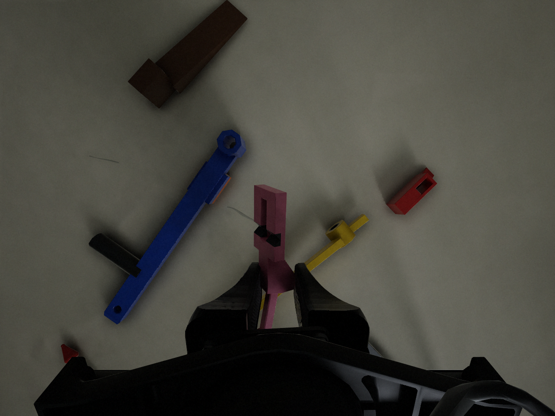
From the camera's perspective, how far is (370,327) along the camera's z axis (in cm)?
24.9

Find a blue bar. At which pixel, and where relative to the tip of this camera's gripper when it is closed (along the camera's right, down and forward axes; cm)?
[192, 204], offset (-6.9, -4.8, 4.6)

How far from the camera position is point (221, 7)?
242mm

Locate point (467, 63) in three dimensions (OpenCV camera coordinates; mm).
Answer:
(168, -128, 248)

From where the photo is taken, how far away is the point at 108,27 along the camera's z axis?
9.60 inches

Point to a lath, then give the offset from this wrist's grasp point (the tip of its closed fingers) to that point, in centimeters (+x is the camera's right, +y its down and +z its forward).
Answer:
[342,235], offset (5.2, -2.4, 4.5)

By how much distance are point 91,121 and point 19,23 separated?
0.343 feet

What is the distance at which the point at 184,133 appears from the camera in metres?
0.246

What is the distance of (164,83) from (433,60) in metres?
0.231

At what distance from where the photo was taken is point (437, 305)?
0.250m

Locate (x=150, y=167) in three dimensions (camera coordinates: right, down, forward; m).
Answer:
(-0.111, -0.036, 0.246)

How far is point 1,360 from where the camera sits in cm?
24.6

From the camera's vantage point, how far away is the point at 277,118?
24.6cm

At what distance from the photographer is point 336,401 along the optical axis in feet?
0.264

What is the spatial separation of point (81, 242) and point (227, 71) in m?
0.197

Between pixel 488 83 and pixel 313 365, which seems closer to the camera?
pixel 313 365

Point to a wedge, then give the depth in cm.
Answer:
[210, 41], 23.7 cm

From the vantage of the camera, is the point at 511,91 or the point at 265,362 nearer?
the point at 265,362

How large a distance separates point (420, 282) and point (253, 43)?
10.11 inches

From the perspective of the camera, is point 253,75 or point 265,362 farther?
point 253,75
